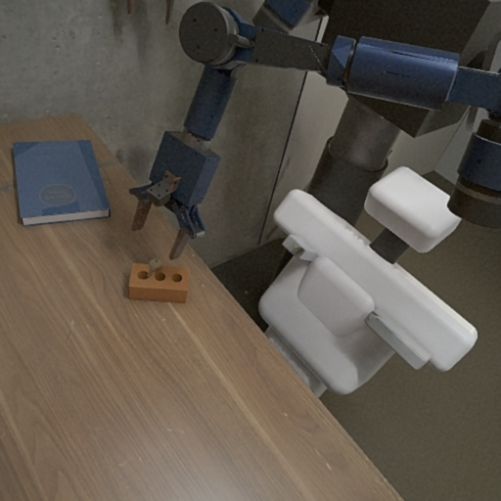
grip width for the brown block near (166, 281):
0.06 meters
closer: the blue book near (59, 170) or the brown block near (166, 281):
the brown block
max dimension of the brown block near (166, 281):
0.10 meters
